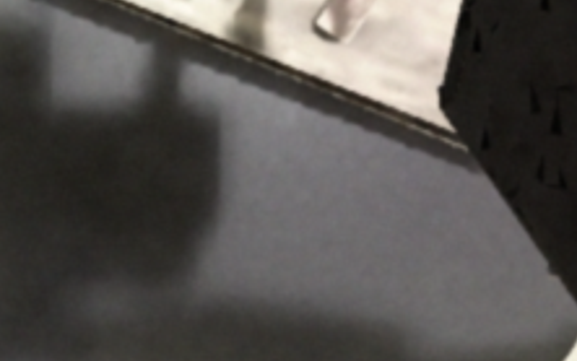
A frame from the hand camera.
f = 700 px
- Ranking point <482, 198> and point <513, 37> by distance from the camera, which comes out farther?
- Point <482, 198>.
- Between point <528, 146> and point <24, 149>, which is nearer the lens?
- Point <528, 146>.
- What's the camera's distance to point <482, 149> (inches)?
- About 3in.
